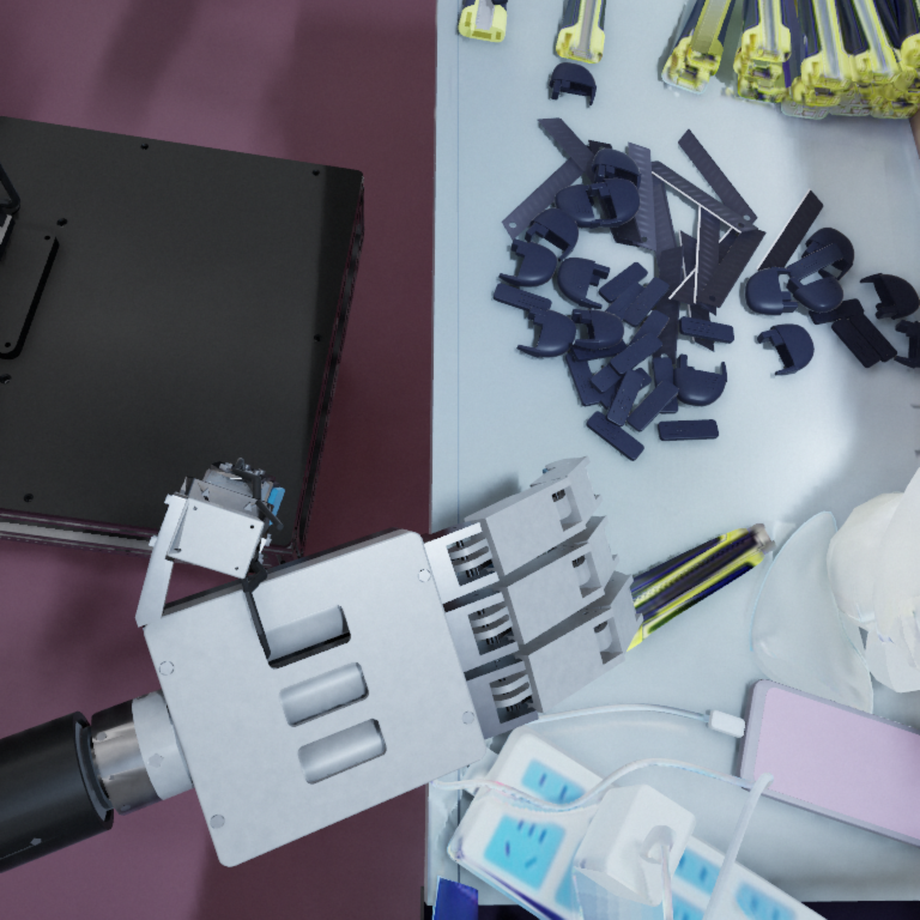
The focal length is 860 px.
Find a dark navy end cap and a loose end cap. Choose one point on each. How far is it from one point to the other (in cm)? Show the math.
Dark navy end cap: pixel (707, 392), depth ≈ 58.8 cm
Loose end cap: pixel (792, 338), depth ≈ 61.2 cm
Offset in the image plane ≈ 7.8 cm
Depth offset = 61.2 − 58.8 = 2.4 cm
Distance = √(offset in the image plane² + depth offset²) = √(7.8² + 2.4²) = 8.2 cm
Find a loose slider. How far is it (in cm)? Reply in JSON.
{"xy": [512, 295], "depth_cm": 61.1}
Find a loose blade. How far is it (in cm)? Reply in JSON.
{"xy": [744, 243], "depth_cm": 64.7}
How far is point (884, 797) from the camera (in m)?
0.497
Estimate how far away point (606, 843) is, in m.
0.404
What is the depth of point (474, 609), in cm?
36.1
